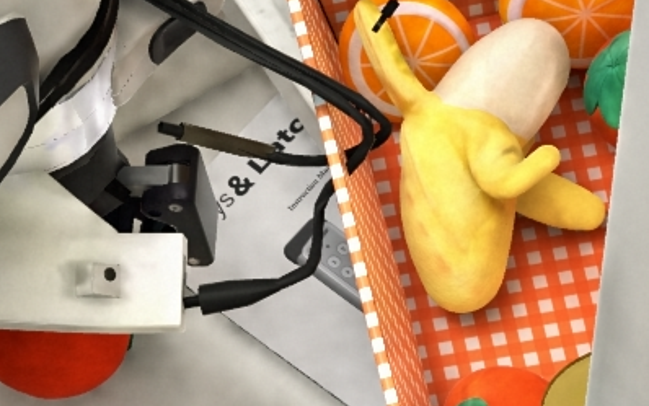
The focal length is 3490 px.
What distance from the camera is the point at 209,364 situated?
61.70 inches

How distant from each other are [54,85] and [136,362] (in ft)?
0.995

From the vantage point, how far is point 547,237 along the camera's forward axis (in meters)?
1.409

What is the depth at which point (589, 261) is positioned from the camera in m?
1.404

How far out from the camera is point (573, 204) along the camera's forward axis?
139.8 centimetres

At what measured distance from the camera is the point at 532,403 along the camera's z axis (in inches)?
51.89

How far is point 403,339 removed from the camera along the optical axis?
4.441ft

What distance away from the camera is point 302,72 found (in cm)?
132.3

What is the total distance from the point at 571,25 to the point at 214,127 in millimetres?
266

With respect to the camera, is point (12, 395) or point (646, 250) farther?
point (12, 395)

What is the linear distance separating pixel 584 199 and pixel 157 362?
257 millimetres

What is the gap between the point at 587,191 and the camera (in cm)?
140.4

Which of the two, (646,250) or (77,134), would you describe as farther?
(77,134)

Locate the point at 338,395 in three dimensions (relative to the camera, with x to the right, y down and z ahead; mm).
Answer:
(6, 85, 1546)

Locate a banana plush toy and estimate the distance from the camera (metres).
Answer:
[470,196], 1.356 metres

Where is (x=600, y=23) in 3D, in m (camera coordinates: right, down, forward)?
(0.112, -0.072, 1.410)

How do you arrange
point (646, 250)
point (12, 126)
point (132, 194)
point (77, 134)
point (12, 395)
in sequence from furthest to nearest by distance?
point (12, 395) > point (132, 194) > point (77, 134) > point (12, 126) > point (646, 250)
